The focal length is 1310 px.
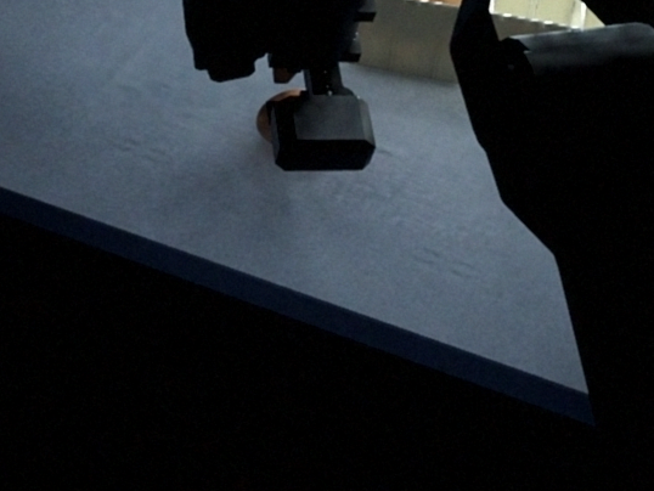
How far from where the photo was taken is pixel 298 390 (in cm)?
178.9

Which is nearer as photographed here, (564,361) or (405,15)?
(564,361)

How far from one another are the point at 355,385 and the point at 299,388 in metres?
0.078

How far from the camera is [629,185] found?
20.03 inches

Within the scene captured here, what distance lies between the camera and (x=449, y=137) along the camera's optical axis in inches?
38.35

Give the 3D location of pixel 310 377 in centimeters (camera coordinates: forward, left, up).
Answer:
(181.0, 2.3, -18.2)

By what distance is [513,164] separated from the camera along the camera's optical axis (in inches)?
20.64

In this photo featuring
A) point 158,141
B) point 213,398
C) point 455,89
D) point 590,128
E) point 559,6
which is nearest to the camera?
point 590,128

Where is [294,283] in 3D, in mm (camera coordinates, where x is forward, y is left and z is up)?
(837, 21, -24)

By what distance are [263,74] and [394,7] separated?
0.375ft

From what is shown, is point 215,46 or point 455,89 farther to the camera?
point 455,89

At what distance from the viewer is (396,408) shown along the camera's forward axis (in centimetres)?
178.0

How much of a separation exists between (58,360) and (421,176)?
982 mm

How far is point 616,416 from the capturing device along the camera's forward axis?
1.664ft

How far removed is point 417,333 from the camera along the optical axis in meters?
0.812

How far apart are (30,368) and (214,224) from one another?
0.974 metres

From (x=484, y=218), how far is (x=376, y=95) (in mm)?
158

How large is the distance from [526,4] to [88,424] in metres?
0.892

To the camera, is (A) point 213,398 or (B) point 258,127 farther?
(A) point 213,398

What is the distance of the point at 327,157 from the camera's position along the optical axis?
0.810 metres

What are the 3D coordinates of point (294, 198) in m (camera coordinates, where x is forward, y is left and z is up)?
(0.903, 0.022, 0.032)

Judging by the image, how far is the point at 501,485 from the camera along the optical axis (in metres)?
1.697

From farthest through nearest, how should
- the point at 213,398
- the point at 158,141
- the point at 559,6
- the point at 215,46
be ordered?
the point at 213,398, the point at 559,6, the point at 158,141, the point at 215,46
